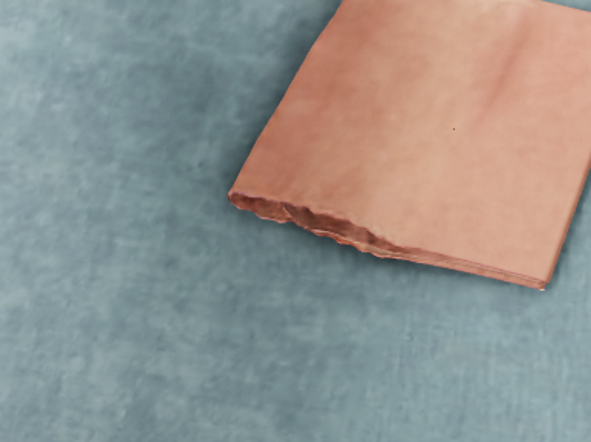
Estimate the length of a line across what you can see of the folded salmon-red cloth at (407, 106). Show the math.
True span ~ 15.9 cm
Opposite edges: (298, 70), (590, 167)
Span in the image = sqrt((590 - 298)**2 + (167 - 70)**2) = 308 px
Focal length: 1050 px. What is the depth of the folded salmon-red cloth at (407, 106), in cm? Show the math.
Distance = focal length * true span / span in the image = 1050 * 15.9 / 308 = 54.2 cm
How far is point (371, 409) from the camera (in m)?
0.523
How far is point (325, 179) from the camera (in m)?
0.542
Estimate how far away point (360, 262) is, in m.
0.543
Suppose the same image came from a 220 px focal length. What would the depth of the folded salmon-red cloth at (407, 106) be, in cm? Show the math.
Distance = focal length * true span / span in the image = 220 * 15.9 / 308 = 11.4 cm
